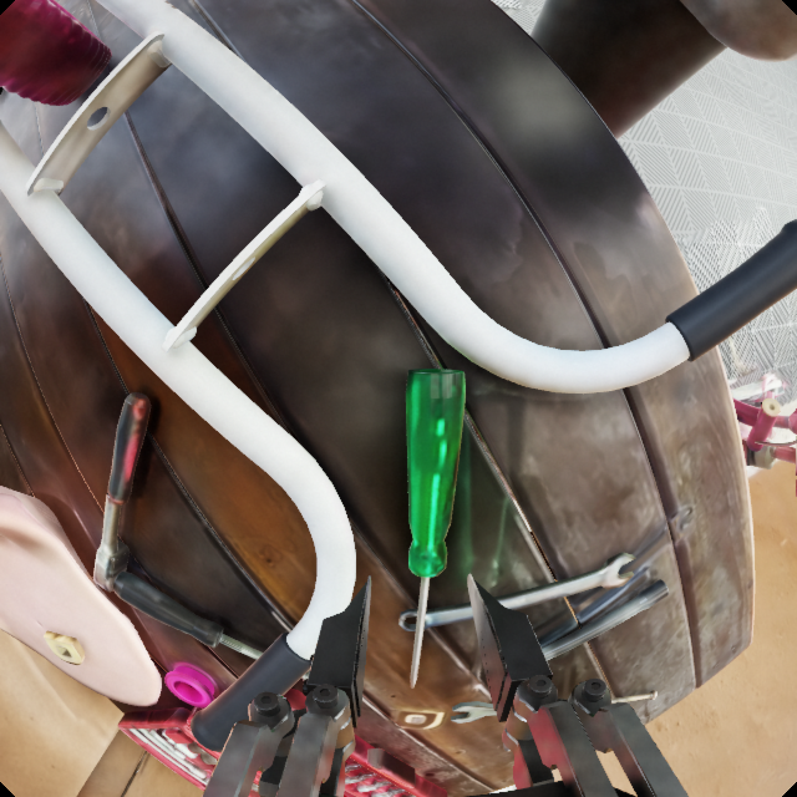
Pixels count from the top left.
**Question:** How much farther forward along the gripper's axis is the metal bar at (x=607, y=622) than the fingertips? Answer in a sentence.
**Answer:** Moving straight along its axis, the tool tip reaches the level of the metal bar at (x=607, y=622) after 5cm.

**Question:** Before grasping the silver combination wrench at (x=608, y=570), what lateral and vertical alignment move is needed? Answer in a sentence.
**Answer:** Before approaching the silver combination wrench at (x=608, y=570), the arm must first move 12cm right and 4cm down.

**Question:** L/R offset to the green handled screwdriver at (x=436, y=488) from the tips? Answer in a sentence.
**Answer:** The sideways correction needed to align the end effector with the green handled screwdriver at (x=436, y=488) is 1cm right.

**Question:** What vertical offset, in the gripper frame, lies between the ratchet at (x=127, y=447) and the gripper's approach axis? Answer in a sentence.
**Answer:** From the hand camera's perspective, the ratchet at (x=127, y=447) is offset from the gripper centerline by 4cm up.

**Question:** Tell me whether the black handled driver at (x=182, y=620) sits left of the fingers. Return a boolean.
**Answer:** true

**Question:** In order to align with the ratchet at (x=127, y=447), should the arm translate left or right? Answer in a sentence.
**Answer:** Relative to my fingers, the ratchet at (x=127, y=447) is on my left.

